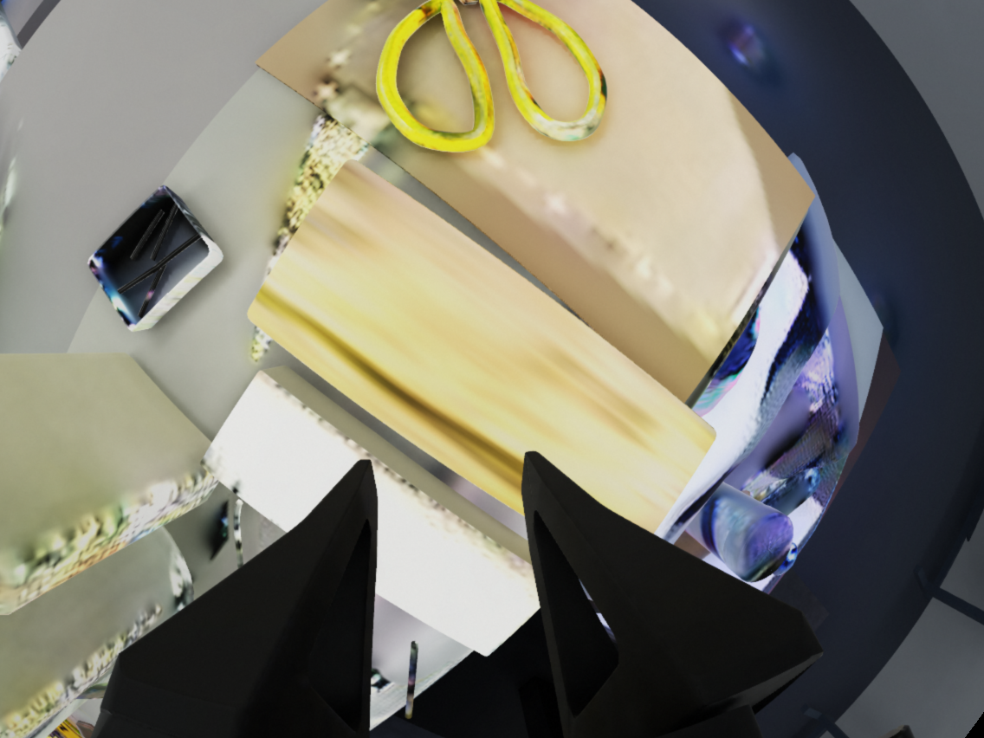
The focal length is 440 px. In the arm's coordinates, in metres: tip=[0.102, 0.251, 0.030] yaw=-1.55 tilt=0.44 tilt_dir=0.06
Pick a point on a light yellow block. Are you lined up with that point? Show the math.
Light yellow block: pixel (444, 342)
Going straight down, the gripper lands at: (447, 433)
Offset right in the picture ≈ 0.001 m
Offset up in the picture ≈ 0.032 m
Picture right, in the arm's axes = (cos(yaw), sin(yaw)) = (cos(-1.55), sin(-1.55)) = (0.021, -1.000)
Picture up, in the arm's axes = (-sin(yaw), cos(yaw)) = (1.000, 0.021)
Move = offset right * picture right + offset up * picture up = 0.001 * (0.021, -1.000) + 0.032 * (1.000, 0.021) = (0.032, 0.000) m
Goal = tip + move = (0.102, 0.251) + (0.032, 0.000) = (0.134, 0.251) m
Length of the move = sqrt(0.032^2 + 0.000^2) = 0.032 m
Lined up (within 0.02 m)? 0.032 >= 0.02, so no
